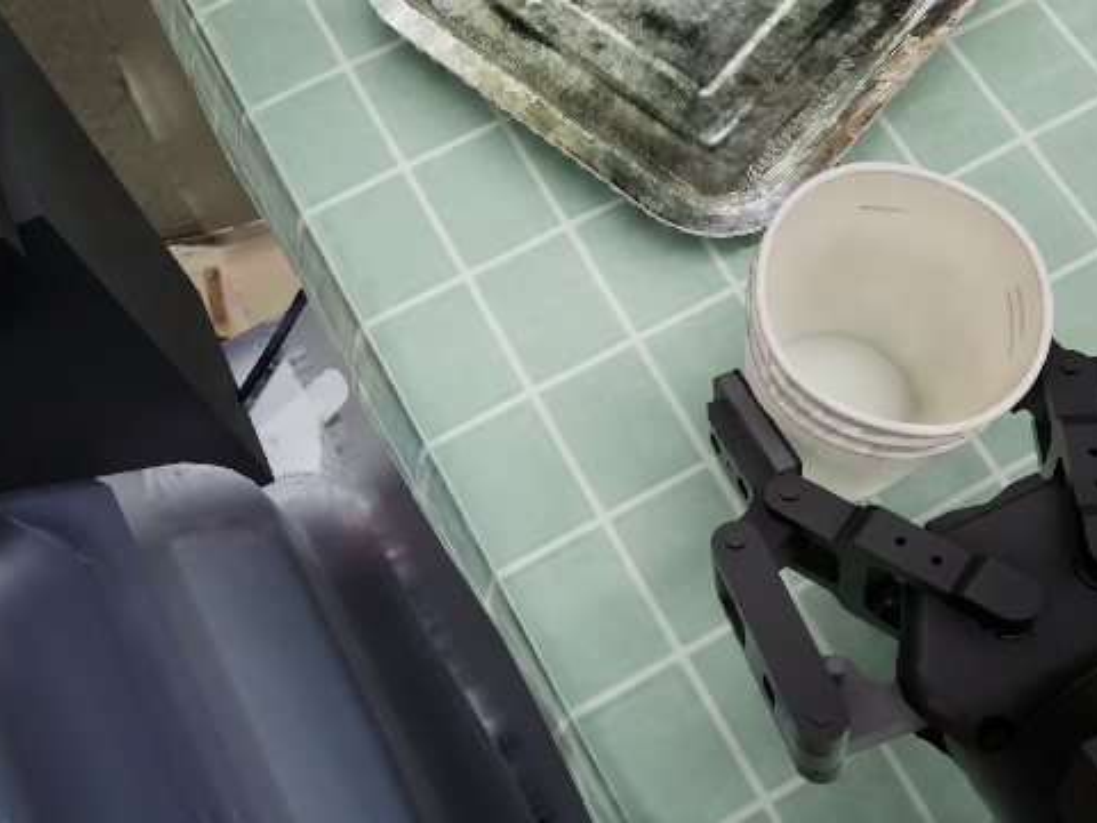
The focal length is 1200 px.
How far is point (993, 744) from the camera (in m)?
0.25
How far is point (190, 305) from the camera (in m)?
0.70
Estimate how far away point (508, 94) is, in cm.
40.3
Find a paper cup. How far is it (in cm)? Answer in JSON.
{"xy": [837, 277], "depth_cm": 33.8}
